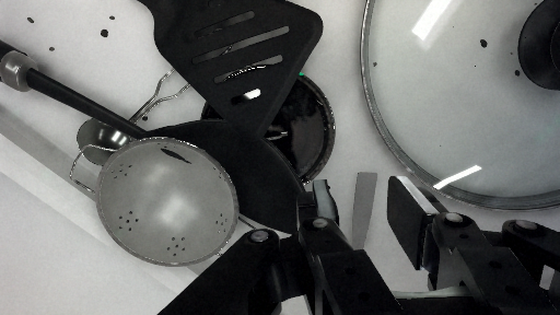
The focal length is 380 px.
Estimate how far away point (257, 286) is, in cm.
11.3
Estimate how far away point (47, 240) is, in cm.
31.8
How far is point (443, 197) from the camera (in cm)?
30.0
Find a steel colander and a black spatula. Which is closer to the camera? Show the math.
Steel colander: pixel (151, 177), depth ≈ 28.8 cm
Black spatula: pixel (279, 82), depth ≈ 22.4 cm
Compare the depths: 22.4 < 28.8
Answer: black spatula
